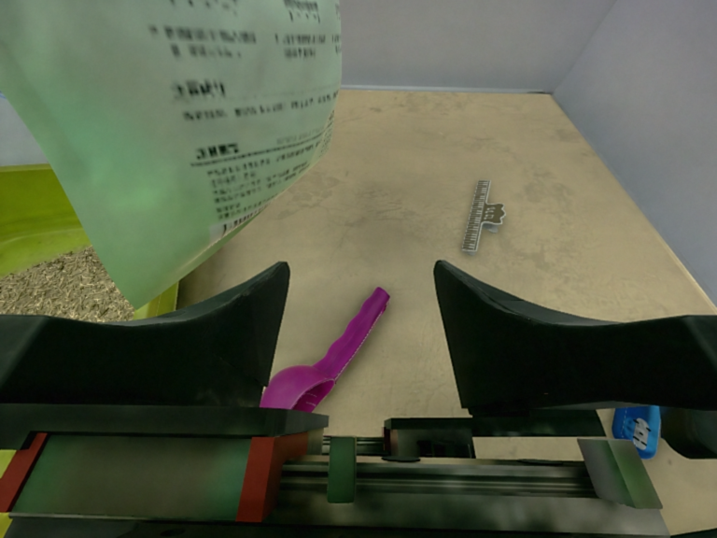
| deeper object, the clip seen at (483, 219) vs the purple scoop seen at (298, 393) | the clip |
| direct distance the clip seen at (483, 219)–the purple scoop seen at (298, 393) | 326 millimeters |
| the surface at (349, 77) distance from lens | 546 millimeters |
